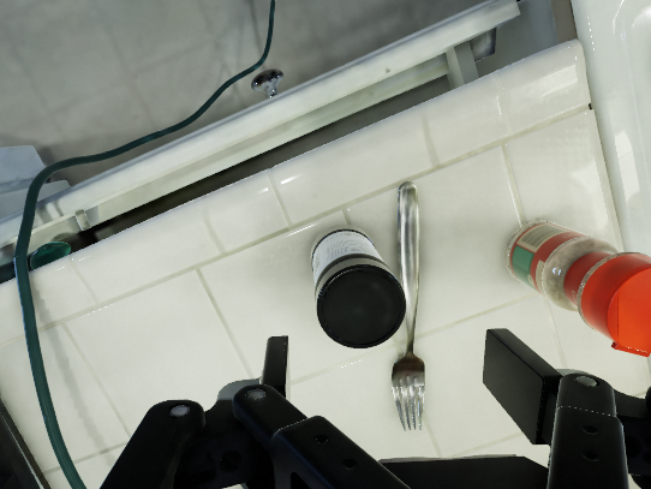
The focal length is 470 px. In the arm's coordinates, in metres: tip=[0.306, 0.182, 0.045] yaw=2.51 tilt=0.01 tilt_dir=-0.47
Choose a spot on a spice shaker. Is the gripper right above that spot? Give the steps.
Spice shaker: at (635, 300)
Where the gripper would land: (362, 297)
Gap right in the picture ~ 0.124 m
Gap up in the picture ~ -0.002 m
Picture right, in the arm's axes = (cos(yaw), sin(yaw)) = (cos(2.51), sin(2.51)) = (-0.807, 0.590)
Picture up, in the arm's axes = (-sin(yaw), cos(yaw)) = (-0.590, -0.807)
Move = gap right * picture right + gap up * picture up = 0.124 * (-0.807, 0.590) + (-0.002) * (-0.590, -0.807) = (-0.099, 0.075) m
New position = tip + move = (0.306, 0.182) + (-0.099, 0.075) = (0.207, 0.257) m
Distance to move = sqrt((-0.099)**2 + 0.075**2) = 0.124 m
Lined up (within 0.02 m)? 0.124 >= 0.02, so no
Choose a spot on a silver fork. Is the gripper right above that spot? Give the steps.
Silver fork: at (413, 368)
Where the gripper would land: (362, 297)
Gap right in the picture ~ 0.052 m
Gap up in the picture ~ -0.093 m
Picture right, in the arm's axes = (cos(yaw), sin(yaw)) = (cos(2.51), sin(2.51)) = (-0.807, 0.590)
Picture up, in the arm's axes = (-sin(yaw), cos(yaw)) = (-0.590, -0.807)
Move = gap right * picture right + gap up * picture up = 0.052 * (-0.807, 0.590) + (-0.093) * (-0.590, -0.807) = (0.013, 0.106) m
New position = tip + move = (0.306, 0.182) + (0.013, 0.106) = (0.319, 0.288) m
Distance to move = sqrt(0.013**2 + 0.106**2) = 0.107 m
Lined up (within 0.02 m)? 0.107 >= 0.02, so no
